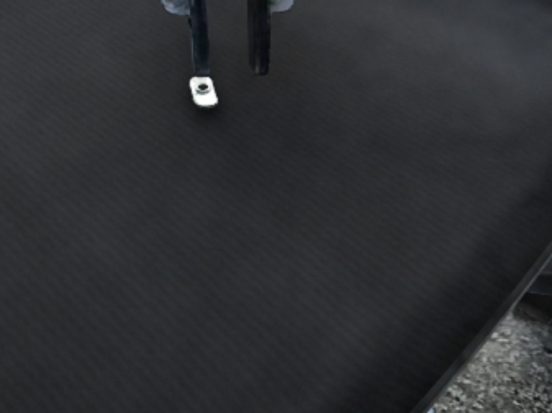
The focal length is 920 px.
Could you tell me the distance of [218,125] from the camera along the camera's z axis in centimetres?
41.4

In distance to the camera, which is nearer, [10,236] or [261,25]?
[10,236]

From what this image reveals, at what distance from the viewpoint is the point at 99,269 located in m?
0.349

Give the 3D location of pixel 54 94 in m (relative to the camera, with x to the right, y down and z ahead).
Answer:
(-0.102, -0.052, 0.426)

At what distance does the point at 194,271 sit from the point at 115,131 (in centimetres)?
9.3

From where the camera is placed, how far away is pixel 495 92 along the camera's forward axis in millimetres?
439

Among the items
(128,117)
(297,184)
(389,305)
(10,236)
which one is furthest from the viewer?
(128,117)

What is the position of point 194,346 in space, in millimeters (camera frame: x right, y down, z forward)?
(-28, 48, 320)

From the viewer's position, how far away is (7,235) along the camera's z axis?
36.3 centimetres

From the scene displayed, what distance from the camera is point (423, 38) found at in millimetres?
480

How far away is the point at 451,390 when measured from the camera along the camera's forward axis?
1.241 meters

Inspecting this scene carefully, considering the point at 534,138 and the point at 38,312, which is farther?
the point at 534,138

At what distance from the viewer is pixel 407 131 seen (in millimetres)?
413

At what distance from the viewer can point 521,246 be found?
36.3 centimetres

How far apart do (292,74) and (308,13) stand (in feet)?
0.200

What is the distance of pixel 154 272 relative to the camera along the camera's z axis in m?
0.347

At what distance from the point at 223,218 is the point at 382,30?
0.556ft

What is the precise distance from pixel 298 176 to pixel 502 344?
3.243 feet

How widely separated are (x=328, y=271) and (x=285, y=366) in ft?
0.167

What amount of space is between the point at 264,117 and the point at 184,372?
14.7 centimetres

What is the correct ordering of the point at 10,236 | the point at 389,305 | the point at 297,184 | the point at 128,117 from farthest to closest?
the point at 128,117
the point at 297,184
the point at 10,236
the point at 389,305

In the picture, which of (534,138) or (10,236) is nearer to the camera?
(10,236)

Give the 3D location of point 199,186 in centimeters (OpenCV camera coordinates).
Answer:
(-3.2, -0.9, 38.4)
